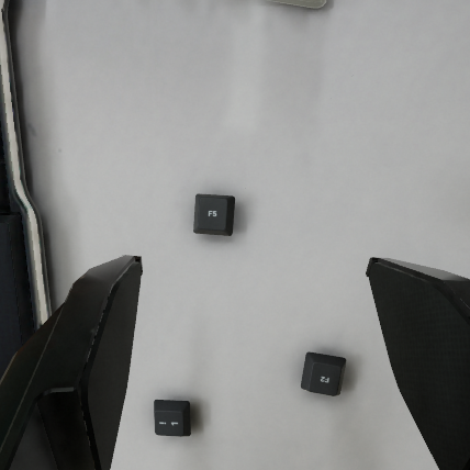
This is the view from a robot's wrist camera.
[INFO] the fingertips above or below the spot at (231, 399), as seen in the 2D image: above
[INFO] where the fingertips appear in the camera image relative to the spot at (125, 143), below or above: below
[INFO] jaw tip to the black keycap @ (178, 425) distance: 123 mm
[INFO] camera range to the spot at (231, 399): 205 mm
